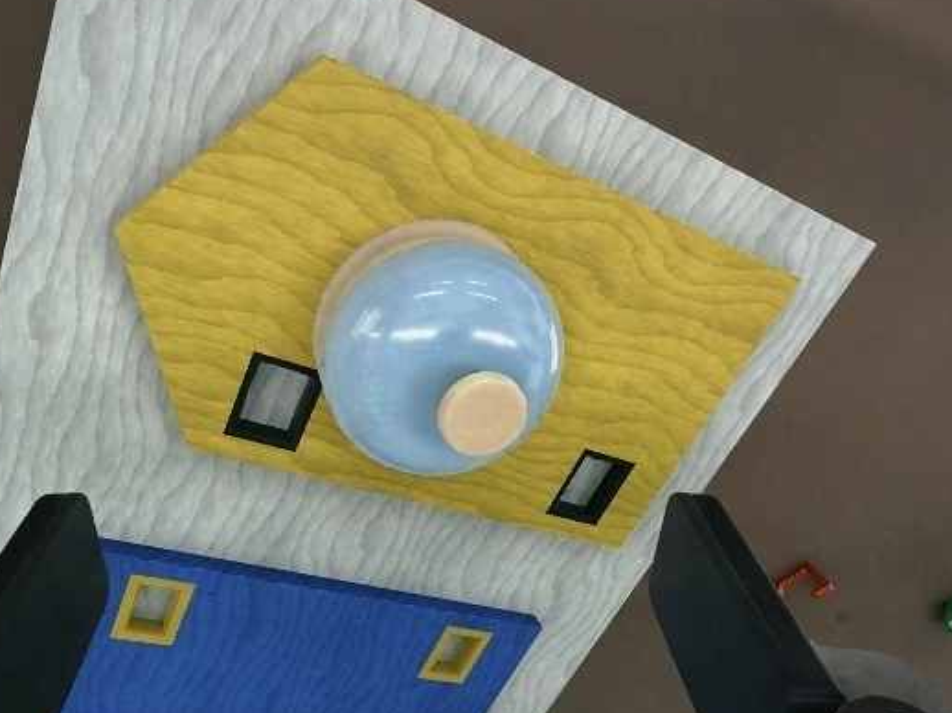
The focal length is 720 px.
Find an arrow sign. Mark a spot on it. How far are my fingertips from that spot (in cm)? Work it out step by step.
Where the fingertips would meet: at (381, 492), depth: about 12.4 cm
Arrow sign: at (256, 228), depth: about 17.0 cm
Forward = object depth - fingertip depth = 17.0 - 12.4 = 4.6 cm
Right of the fingertips: about -3.0 cm
Down from the fingertips: about -5.7 cm
Total distance = sqrt(forward^2 + right^2 + down^2) = sqrt(4.6^2 + (-3.0)^2 + (-5.7)^2) = 7.9 cm
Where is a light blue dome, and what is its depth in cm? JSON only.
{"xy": [440, 383], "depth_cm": 16.1}
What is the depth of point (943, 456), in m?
0.40
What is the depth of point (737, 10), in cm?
26.1
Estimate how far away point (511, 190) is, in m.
0.18
